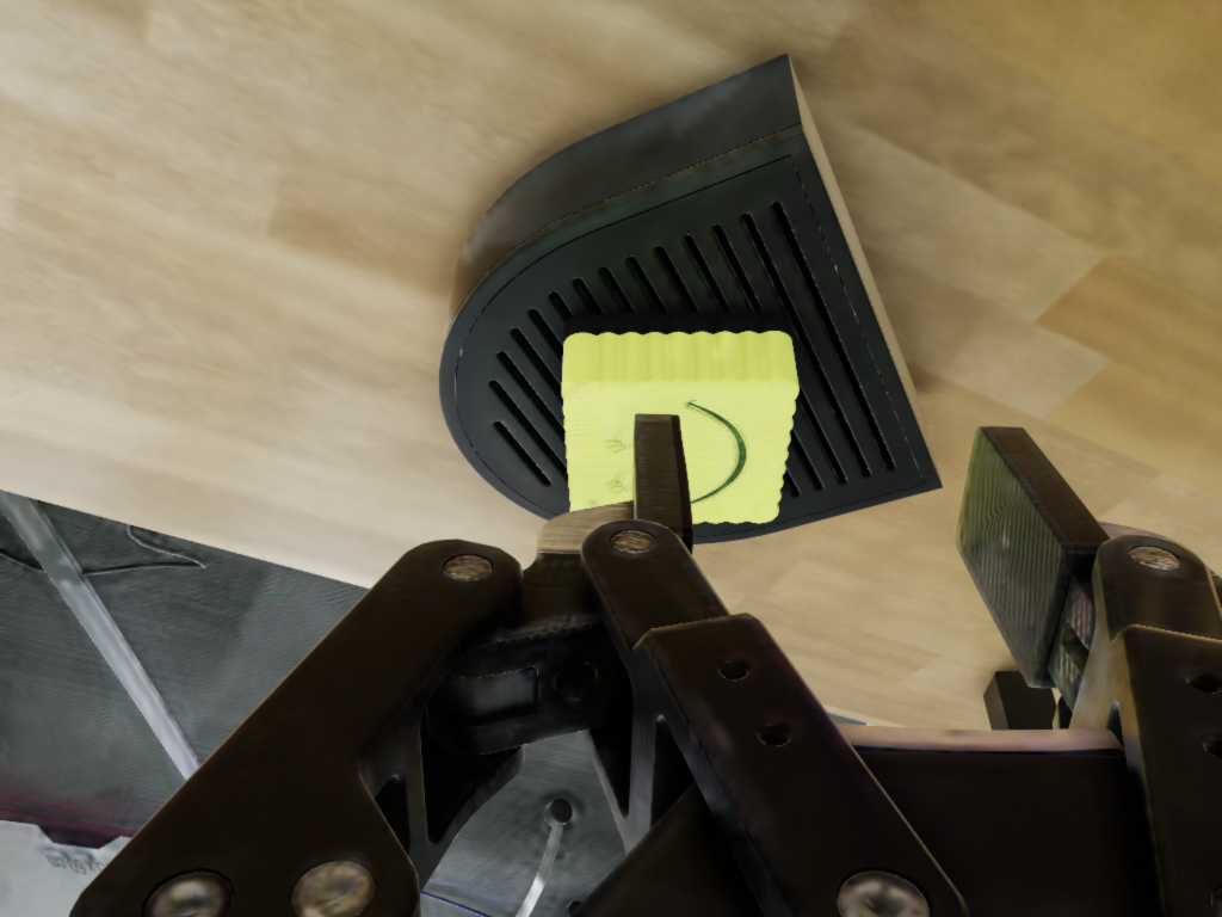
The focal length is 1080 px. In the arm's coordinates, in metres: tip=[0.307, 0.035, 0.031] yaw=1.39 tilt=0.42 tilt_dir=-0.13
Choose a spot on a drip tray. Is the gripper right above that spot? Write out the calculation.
Drip tray: pixel (647, 145)
Going straight down, the gripper lands at: (775, 199)
Error right in the image ≈ -0.025 m
Error up in the image ≈ 0.002 m
Image right, in the arm's axes = (cos(yaw), sin(yaw)) = (cos(1.39), sin(1.39)) = (0.180, 0.984)
Image up, in the arm's axes = (-sin(yaw), cos(yaw)) = (-0.984, 0.180)
Move = error right * image right + error up * image up = -0.025 * (0.180, 0.984) + 0.002 * (-0.984, 0.180) = (-0.006, -0.024) m
Goal = tip + move = (0.307, 0.035) + (-0.006, -0.024) = (0.301, 0.011) m
Distance to move = sqrt((-0.006)^2 + (-0.024)^2) = 0.025 m
Lined up (within 0.02 m)? 0.025 >= 0.02, so no
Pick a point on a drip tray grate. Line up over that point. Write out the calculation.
Drip tray grate: pixel (587, 251)
Going straight down, the gripper lands at: (775, 199)
Error right in the image ≈ -0.037 m
Error up in the image ≈ -0.014 m
Image right, in the arm's axes = (cos(yaw), sin(yaw)) = (cos(1.39), sin(1.39)) = (0.180, 0.984)
Image up, in the arm's axes = (-sin(yaw), cos(yaw)) = (-0.984, 0.180)
Move = error right * image right + error up * image up = -0.037 * (0.180, 0.984) + (-0.014) * (-0.984, 0.180) = (0.007, -0.039) m
Goal = tip + move = (0.307, 0.035) + (0.007, -0.039) = (0.314, -0.004) m
Distance to move = sqrt(0.007^2 + (-0.039)^2) = 0.040 m
Lined up before the move (within 0.02 m)? 0.040 >= 0.02, so no
